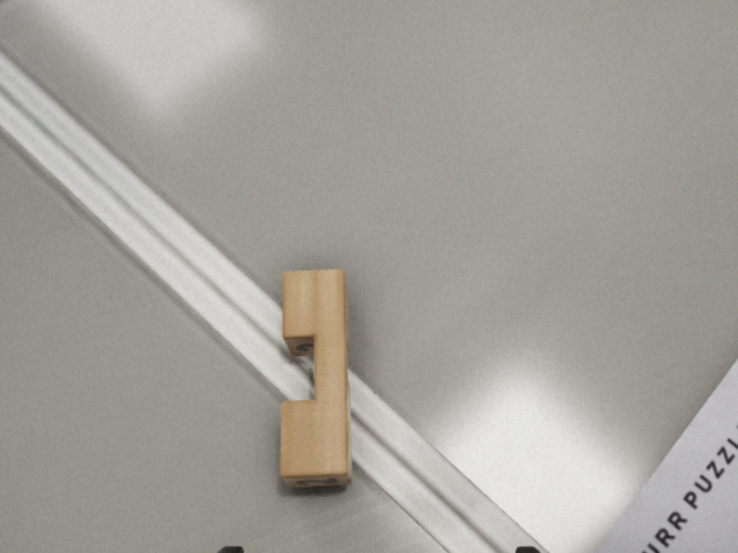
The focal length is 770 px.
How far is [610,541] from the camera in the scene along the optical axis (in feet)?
0.700

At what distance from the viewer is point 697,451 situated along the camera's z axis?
222 millimetres

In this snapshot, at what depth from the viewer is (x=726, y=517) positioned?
0.214 m

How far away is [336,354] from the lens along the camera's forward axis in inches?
8.80

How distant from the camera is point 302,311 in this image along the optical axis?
0.752ft

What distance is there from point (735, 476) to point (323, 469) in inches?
4.76

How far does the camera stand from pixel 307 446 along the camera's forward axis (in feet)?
0.698

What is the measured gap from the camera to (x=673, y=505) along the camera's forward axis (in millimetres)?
216

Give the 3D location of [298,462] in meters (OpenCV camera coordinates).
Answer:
(-0.019, 0.051, 0.211)

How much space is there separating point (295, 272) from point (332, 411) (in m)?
0.045

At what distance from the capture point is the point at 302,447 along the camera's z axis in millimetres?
213

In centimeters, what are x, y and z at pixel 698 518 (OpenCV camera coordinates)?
(9.5, 7.0, 21.5)

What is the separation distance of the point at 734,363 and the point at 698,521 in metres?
0.051
